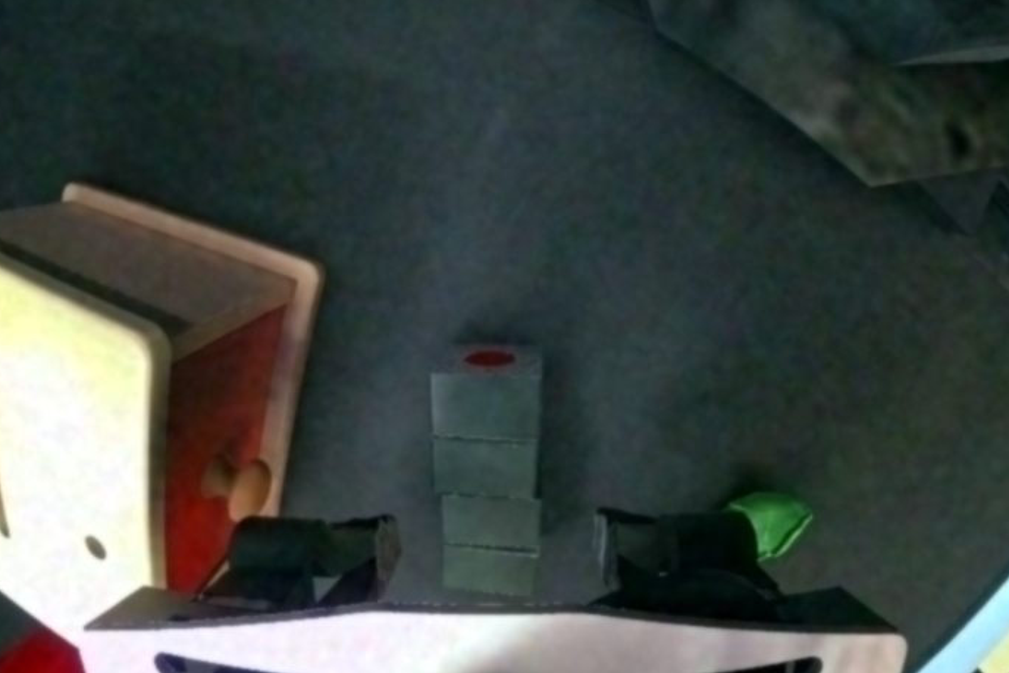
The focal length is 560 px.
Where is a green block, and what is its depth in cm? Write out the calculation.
Pixel: (516, 522)
Edge pixels: (439, 497), (541, 500)
Span in the image = √((541 − 439)² + (500 − 497)²) = 102 px
Real span ≈ 3.7 cm
Depth = focal length × real span / span in the image = 560 × 3.7 / 102 = 20.3 cm
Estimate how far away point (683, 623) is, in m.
0.073
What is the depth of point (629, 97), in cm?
18.3
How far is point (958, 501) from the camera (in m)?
0.224
